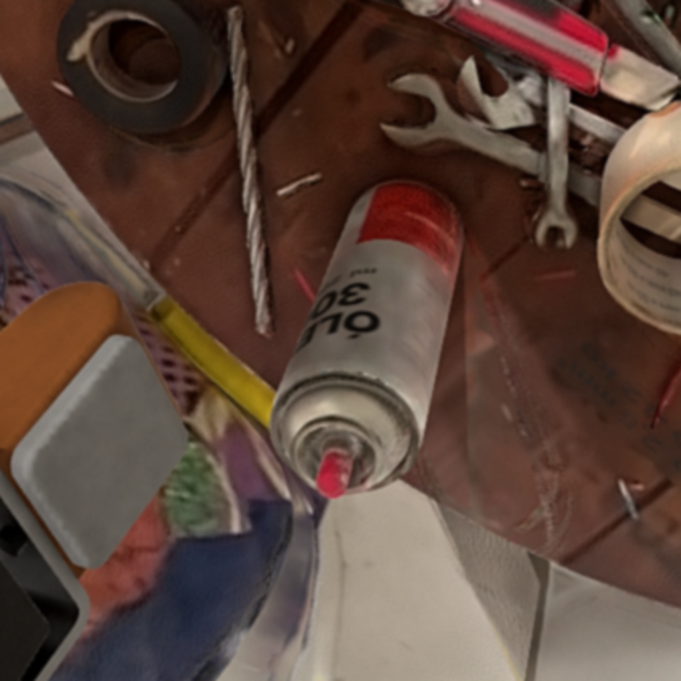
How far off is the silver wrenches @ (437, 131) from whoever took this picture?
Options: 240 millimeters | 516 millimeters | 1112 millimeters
516 millimeters
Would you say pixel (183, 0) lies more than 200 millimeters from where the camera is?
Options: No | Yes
Yes
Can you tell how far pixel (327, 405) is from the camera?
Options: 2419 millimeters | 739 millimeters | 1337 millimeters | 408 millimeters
408 millimeters
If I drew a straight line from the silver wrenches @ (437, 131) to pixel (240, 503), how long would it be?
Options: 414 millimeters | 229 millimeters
229 millimeters
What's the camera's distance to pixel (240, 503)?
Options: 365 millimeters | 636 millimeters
636 millimeters
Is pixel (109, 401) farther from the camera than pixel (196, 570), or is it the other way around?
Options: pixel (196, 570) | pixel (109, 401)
pixel (196, 570)
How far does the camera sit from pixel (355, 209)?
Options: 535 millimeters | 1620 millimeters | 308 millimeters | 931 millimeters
535 millimeters
